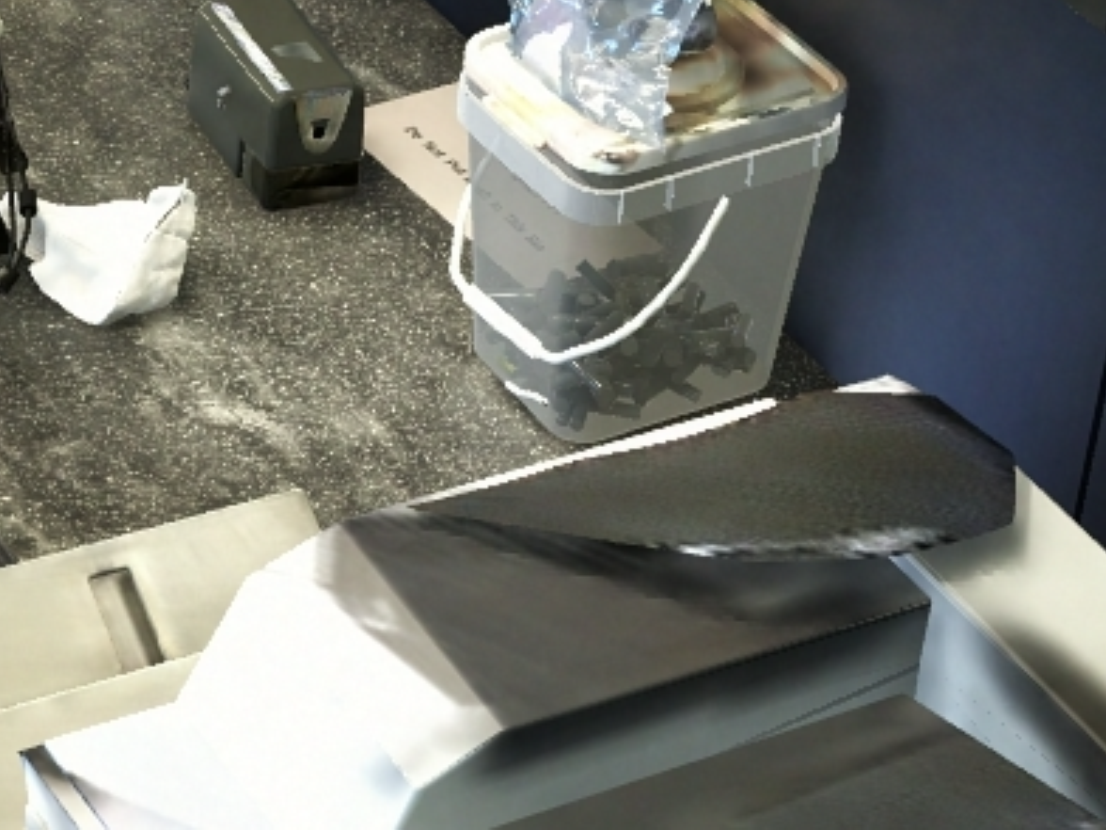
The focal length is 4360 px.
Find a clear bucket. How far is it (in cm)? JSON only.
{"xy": [562, 292], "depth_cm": 298.6}
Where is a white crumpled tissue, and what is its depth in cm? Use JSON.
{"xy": [111, 255], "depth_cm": 313.9}
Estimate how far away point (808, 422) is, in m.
2.556
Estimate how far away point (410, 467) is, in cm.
301.6
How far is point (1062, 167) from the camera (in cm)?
286.6
